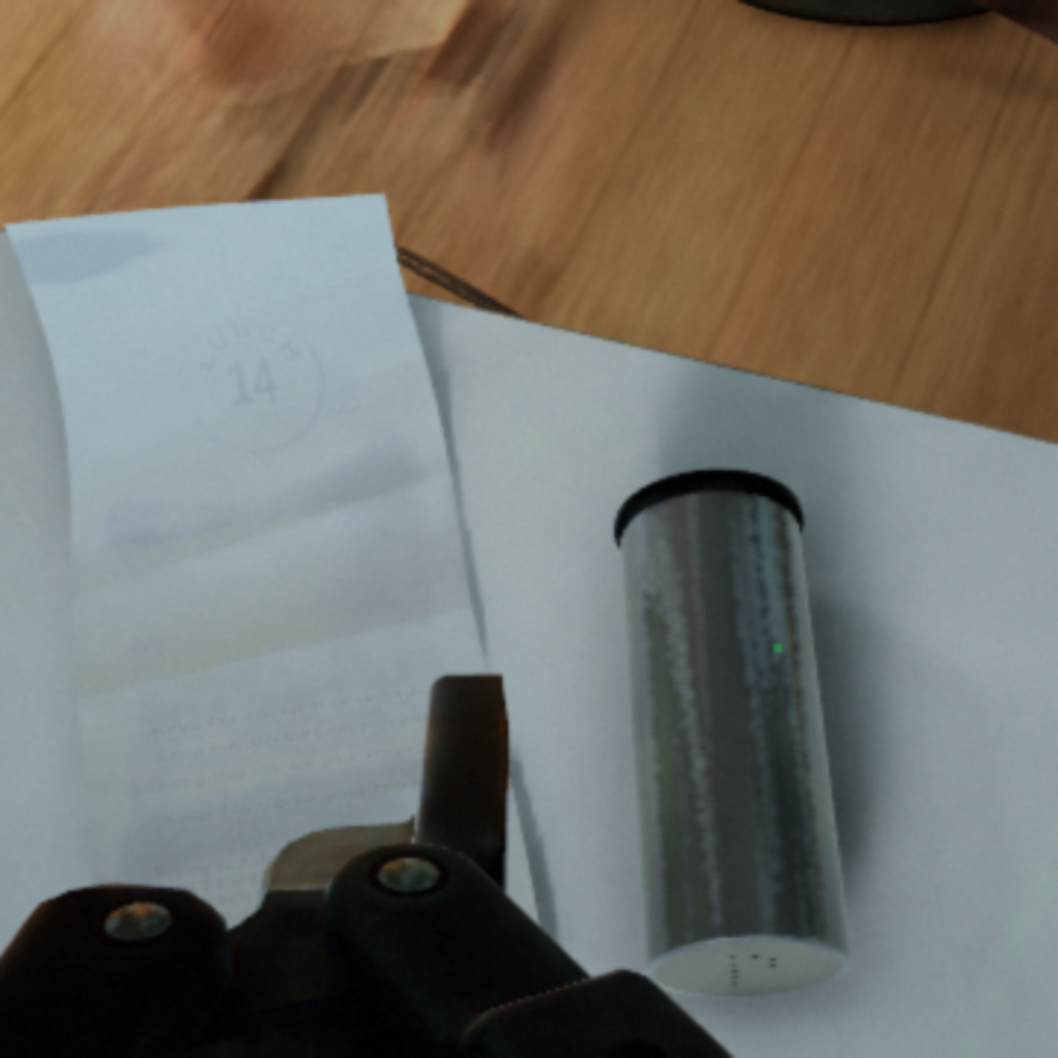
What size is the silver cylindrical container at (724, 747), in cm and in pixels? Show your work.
Physical size ≈ 8.7 cm
Opposite edges: (710, 470), (750, 996)
Apparent size = √((750 - 710)² + (996 - 470)²) = 528 px
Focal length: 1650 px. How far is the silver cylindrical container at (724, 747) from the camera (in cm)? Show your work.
Depth = focal length × physical size / apparent size = 1650 × 8.7 / 528 = 27.2 cm
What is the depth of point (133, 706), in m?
0.311
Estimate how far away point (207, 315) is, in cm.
34.5
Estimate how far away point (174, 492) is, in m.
0.335
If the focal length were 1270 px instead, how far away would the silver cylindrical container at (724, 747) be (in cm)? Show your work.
Depth = focal length × physical size / apparent size = 1270 × 8.7 / 528 = 20.9 cm
